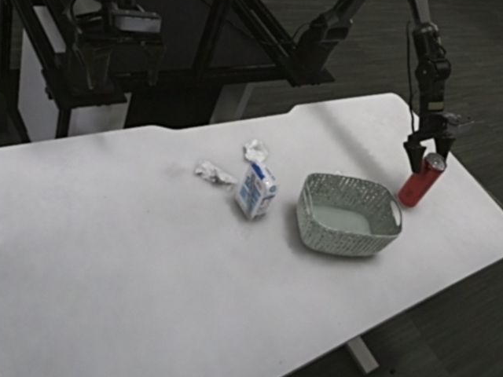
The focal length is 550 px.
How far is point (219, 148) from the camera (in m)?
1.22
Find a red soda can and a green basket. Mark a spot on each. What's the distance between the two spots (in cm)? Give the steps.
Red soda can: at (435, 167), depth: about 124.7 cm
Green basket: at (317, 229), depth: about 106.5 cm
Difference across the image: about 29.1 cm
Depth difference = 124.7 - 106.5 = 18.2 cm
Distance = sqrt(difference across the image^2 + depth difference^2) = sqrt(29.1^2 + 18.2^2) = 34.3 cm
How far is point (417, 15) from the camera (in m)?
1.21
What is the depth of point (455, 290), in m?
2.28
